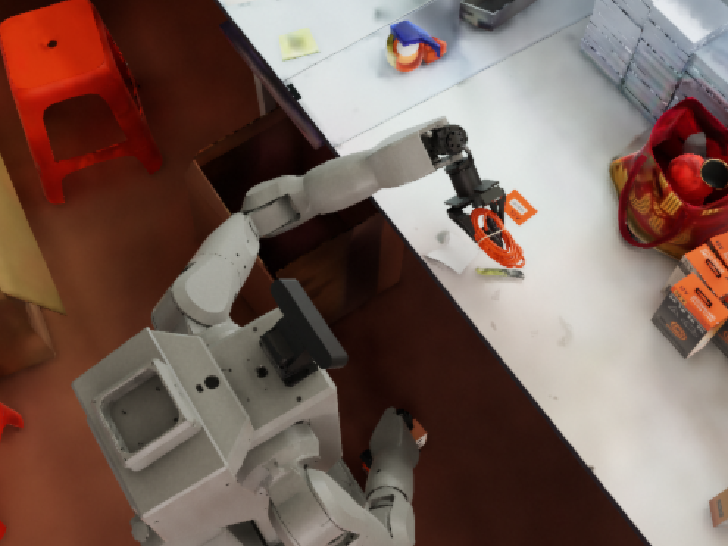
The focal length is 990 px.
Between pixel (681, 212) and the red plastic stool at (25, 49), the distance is 1.83 meters.
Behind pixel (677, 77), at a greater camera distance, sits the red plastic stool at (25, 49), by 0.64 meters.
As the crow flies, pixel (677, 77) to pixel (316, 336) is 1.05 meters.
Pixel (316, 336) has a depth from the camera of 1.55 meters.
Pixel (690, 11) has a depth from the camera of 2.05 meters.
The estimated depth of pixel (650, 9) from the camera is 2.07 meters.
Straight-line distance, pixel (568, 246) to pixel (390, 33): 0.66 meters.
